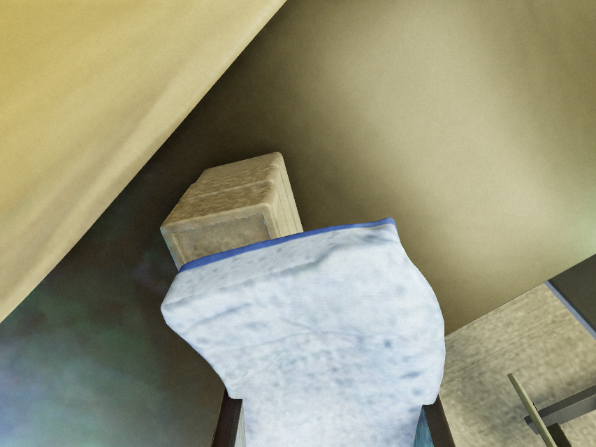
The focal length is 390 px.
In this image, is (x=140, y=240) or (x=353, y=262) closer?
(x=353, y=262)

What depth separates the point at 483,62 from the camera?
223 mm

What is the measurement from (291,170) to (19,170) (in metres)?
0.198

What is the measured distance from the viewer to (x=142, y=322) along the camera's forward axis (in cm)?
31.7

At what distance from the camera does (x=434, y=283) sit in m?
0.292

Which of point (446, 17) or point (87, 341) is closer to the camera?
point (446, 17)

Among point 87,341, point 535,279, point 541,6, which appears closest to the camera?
point 541,6

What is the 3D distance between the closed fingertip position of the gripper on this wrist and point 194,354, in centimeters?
22.5

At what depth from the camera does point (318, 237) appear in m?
0.103

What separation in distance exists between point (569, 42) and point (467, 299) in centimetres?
18.1

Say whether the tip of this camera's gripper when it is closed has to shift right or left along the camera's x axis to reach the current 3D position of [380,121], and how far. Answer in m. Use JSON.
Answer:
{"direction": "right", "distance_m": 0.041}

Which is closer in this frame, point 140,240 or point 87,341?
point 140,240

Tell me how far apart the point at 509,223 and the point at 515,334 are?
118.3cm

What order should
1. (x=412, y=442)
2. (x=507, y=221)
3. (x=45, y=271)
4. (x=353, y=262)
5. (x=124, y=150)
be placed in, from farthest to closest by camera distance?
(x=507, y=221) > (x=45, y=271) > (x=124, y=150) > (x=412, y=442) > (x=353, y=262)

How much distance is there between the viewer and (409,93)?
9.13 inches

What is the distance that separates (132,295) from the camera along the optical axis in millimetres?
305

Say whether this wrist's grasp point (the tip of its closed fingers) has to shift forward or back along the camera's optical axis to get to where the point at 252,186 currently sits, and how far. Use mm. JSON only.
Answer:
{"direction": "forward", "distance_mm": 63}

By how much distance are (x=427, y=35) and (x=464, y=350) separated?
4.201 ft

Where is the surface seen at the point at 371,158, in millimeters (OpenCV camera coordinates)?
(47, -42, 250)

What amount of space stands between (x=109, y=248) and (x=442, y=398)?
141.6 cm

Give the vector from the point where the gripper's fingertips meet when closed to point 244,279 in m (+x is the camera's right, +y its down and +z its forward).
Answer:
(-0.023, -0.039, -0.037)

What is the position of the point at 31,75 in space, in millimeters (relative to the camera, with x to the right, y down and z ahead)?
(-26, -15, 40)

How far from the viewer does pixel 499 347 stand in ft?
4.176

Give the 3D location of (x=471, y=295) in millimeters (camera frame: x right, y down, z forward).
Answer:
(133, 55, 296)

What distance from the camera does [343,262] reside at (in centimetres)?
9.2

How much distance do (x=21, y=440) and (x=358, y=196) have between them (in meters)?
0.400

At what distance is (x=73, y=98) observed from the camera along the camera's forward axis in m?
0.057
